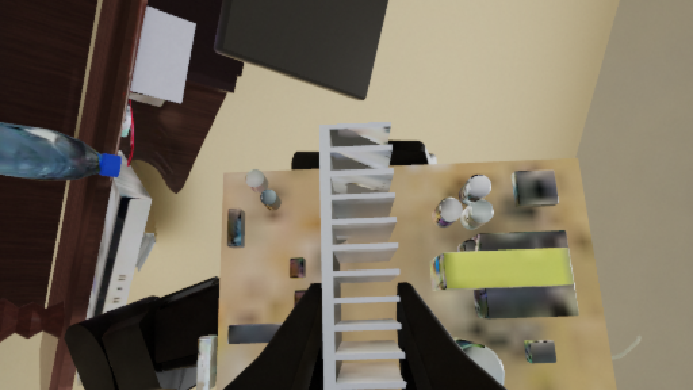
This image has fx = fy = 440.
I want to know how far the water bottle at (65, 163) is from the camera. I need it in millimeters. Approx. 543mm
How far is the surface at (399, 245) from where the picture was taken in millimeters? Approx. 141mm
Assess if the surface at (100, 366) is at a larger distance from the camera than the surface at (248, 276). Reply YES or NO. YES
